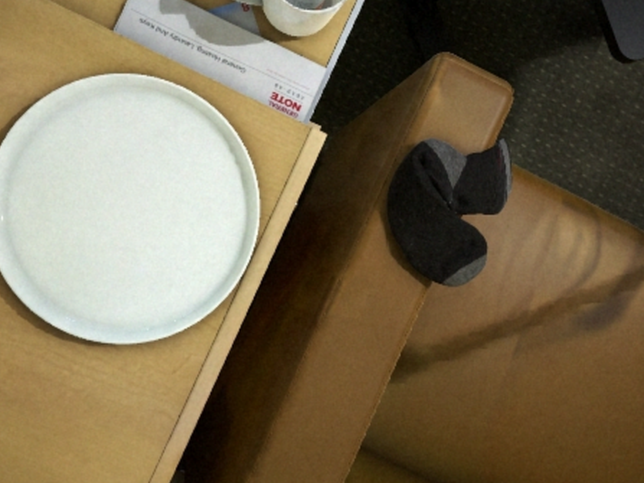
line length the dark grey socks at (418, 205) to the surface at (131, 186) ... 29.7 cm.
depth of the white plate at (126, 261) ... 63.6 cm.
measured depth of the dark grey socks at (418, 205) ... 69.7 cm.
